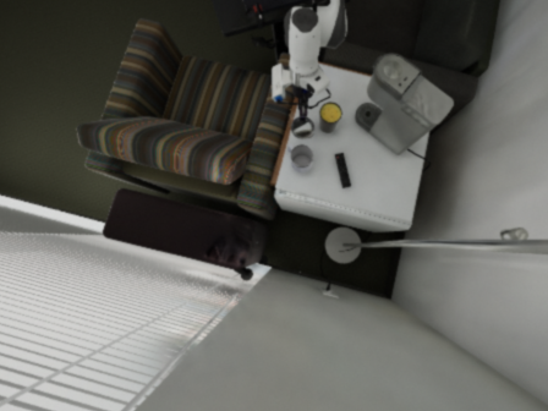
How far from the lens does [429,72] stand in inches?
42.65

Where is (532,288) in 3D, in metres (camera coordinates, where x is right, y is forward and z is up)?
(0.726, 0.564, -0.230)

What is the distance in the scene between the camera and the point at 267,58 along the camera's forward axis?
188.4 cm

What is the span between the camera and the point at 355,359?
0.505 metres

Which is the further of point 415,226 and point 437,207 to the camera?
point 415,226

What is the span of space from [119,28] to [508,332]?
9.415 ft

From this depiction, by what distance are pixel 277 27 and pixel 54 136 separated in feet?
5.749

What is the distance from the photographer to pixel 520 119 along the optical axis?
0.759 metres

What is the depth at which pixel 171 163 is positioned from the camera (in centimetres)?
104.7

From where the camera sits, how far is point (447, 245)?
48.0 cm

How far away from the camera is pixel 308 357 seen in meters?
0.470

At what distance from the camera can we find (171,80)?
1.462 m

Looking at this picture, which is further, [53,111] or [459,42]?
[53,111]

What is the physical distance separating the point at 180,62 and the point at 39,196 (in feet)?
4.503

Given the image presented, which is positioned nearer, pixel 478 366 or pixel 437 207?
pixel 478 366

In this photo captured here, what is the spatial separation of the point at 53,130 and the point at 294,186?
6.353 ft

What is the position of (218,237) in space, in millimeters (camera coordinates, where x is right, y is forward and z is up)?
(-243, 1220, -163)
